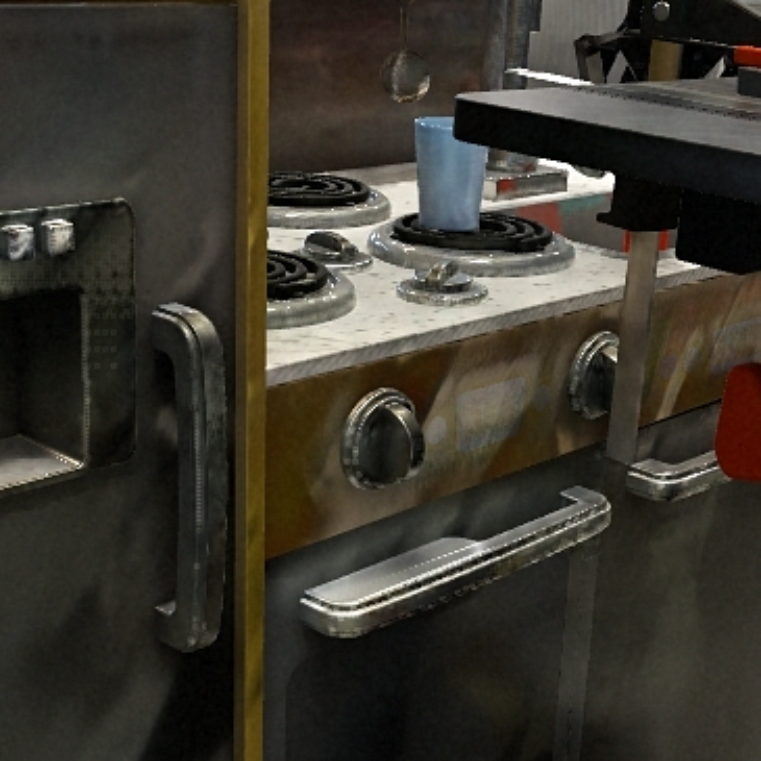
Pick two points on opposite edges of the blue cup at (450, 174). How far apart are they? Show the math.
Physical size ≈ 4.3 cm
Opposite edges: (417, 174), (485, 174)
Size in the image = 485 − 417 = 68 px
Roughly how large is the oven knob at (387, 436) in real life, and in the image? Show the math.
Physical size ≈ 4.6 cm
Opposite edges: (387, 396), (387, 483)
Size in the image = 483 − 396 = 87 px
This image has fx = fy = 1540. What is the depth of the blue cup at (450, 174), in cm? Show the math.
Distance = focal length × physical size / size in the image = 1540 × 4.3 / 68 = 97.4 cm
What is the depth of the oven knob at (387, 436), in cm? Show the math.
Distance = focal length × physical size / size in the image = 1540 × 4.6 / 87 = 81.4 cm
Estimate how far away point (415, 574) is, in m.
0.837
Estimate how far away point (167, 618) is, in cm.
72.4
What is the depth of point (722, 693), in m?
1.217
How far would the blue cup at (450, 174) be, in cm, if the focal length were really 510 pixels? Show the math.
Distance = focal length × physical size / size in the image = 510 × 4.3 / 68 = 32.2 cm
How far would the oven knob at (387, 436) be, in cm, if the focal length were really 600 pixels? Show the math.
Distance = focal length × physical size / size in the image = 600 × 4.6 / 87 = 31.7 cm
